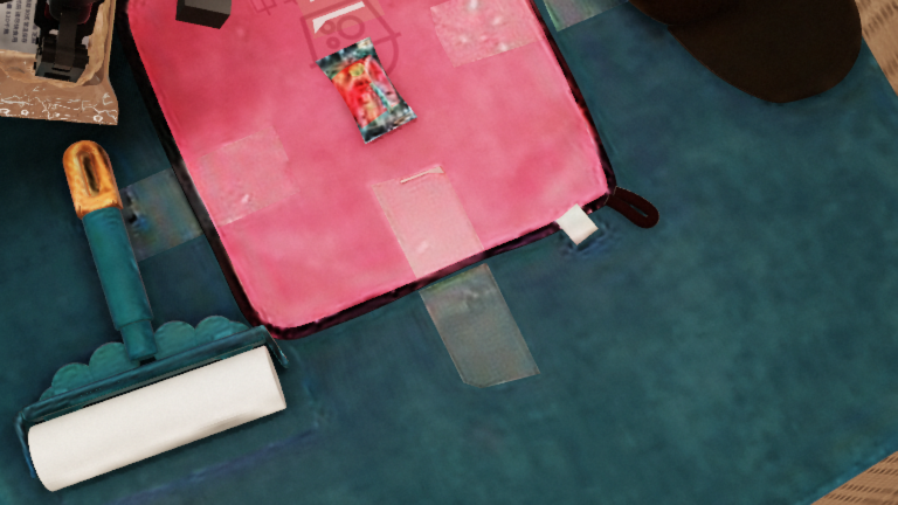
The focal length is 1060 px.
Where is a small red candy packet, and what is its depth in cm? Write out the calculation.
Pixel: (351, 81)
Edges: (342, 49), (390, 130)
Span in the image = sqrt((390 - 342)**2 + (130 - 49)**2) = 94 px
Real span ~ 7.1 cm
Depth = focal length * real span / span in the image = 1060 * 7.1 / 94 = 80.1 cm
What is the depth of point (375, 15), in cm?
77.9
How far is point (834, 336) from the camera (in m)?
0.770
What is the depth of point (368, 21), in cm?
77.8
